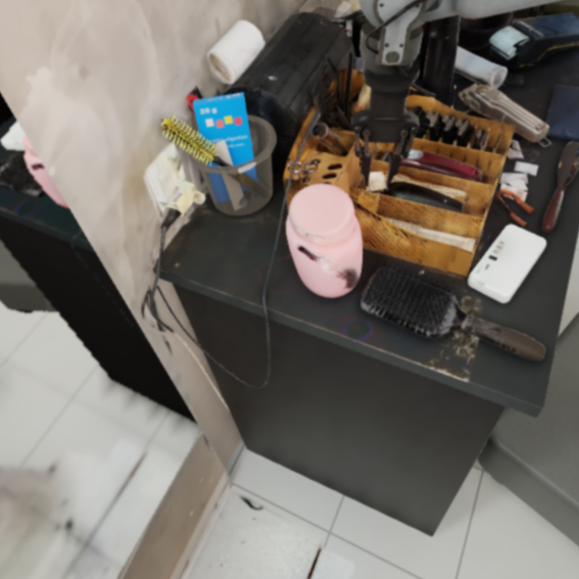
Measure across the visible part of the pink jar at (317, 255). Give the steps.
True size ≈ 10.3 cm
Endpoints: (292, 255), (362, 257)
Size in the image = √((362 − 292)² + (257 − 255)²) = 70 px
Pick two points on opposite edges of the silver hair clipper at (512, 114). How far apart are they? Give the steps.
True size ≈ 18.6 cm
Endpoints: (465, 89), (547, 133)
Size in the image = √((547 − 465)² + (133 − 89)²) = 93 px
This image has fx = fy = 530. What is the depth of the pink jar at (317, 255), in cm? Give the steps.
Depth = focal length × true size ÷ size in the image = 530 × 10.3 ÷ 70 = 78.0 cm
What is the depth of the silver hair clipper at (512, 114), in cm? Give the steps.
Depth = focal length × true size ÷ size in the image = 530 × 18.6 ÷ 93 = 106.0 cm
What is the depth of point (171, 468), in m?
1.191
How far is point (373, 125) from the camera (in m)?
0.734
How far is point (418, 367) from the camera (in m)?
0.760
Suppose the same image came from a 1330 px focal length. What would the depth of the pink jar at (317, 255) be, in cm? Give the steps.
Depth = focal length × true size ÷ size in the image = 1330 × 10.3 ÷ 70 = 195.7 cm
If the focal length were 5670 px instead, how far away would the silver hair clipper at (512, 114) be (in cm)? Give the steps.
Depth = focal length × true size ÷ size in the image = 5670 × 18.6 ÷ 93 = 1134.0 cm
